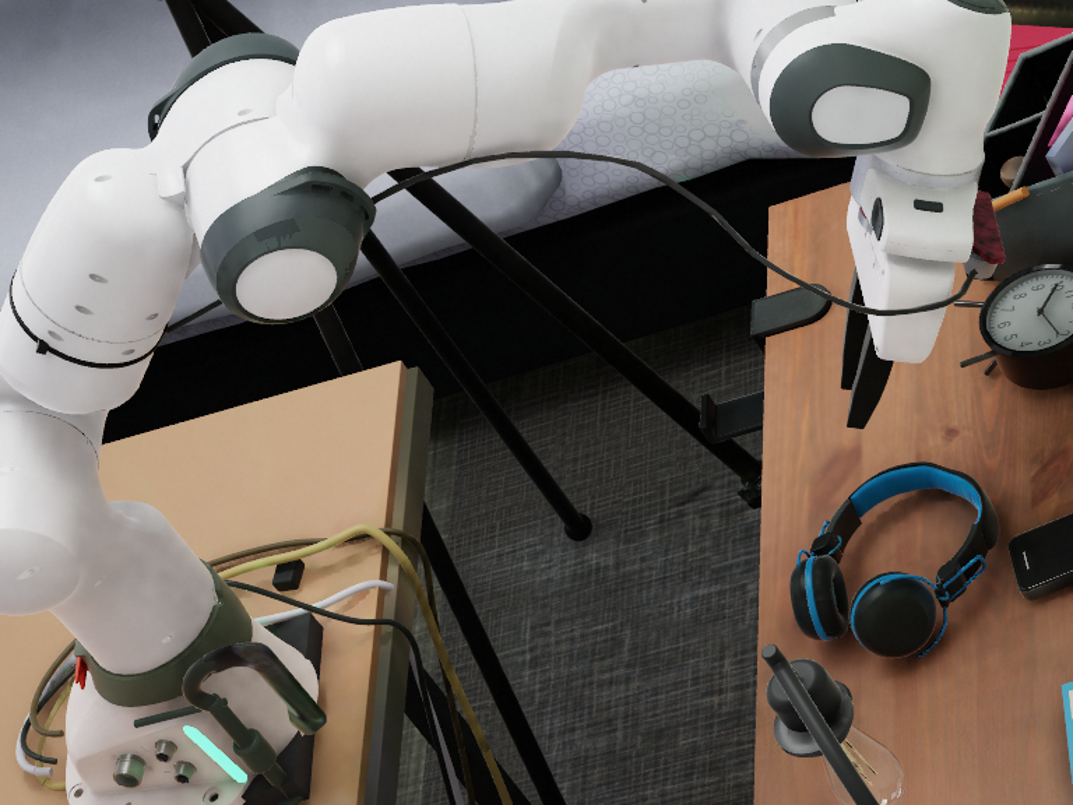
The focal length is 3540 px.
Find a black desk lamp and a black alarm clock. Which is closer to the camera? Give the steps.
Black desk lamp: pixel (819, 699), depth ≈ 210.0 cm
Black alarm clock: pixel (1038, 348), depth ≈ 266.1 cm
Depths: 210.0 < 266.1
Closer: black desk lamp
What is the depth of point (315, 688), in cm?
278.9
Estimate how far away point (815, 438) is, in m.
2.78
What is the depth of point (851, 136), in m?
2.42
